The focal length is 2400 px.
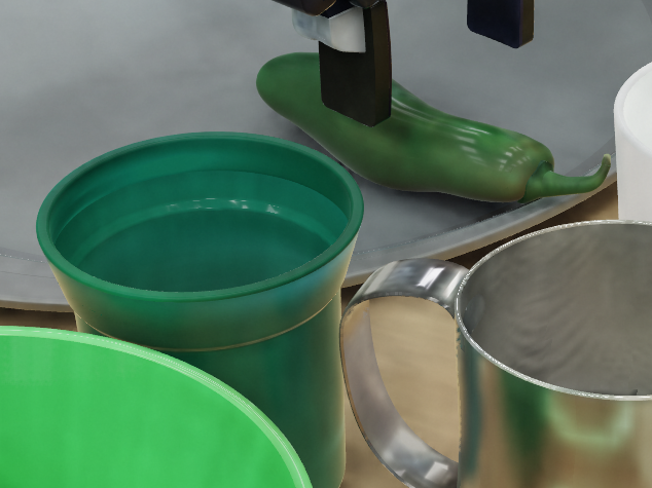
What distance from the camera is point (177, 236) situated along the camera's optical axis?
1.972 feet

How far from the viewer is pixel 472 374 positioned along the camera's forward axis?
1.669 ft

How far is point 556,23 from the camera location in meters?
0.808

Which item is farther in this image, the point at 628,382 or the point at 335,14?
the point at 335,14

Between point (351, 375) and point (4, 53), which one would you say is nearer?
point (351, 375)

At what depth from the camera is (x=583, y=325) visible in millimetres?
557

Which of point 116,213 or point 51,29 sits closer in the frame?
point 116,213

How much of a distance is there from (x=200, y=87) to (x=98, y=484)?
26.0 centimetres

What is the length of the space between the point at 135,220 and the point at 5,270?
0.092m

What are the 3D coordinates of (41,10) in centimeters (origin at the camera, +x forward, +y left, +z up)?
(83.2, 9.8, 8.1)

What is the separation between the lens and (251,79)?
0.782 m

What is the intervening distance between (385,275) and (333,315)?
0.032 metres

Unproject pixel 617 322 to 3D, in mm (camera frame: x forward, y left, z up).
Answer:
(557, -68, -18)

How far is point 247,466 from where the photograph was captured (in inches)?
20.08

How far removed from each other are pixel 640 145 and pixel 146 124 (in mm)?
228

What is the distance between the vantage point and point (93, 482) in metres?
0.541

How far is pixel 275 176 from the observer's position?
59.4 centimetres

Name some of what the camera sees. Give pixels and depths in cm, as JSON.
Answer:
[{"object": "small green chili pepper", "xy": [451, 150], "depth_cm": 68.7}]
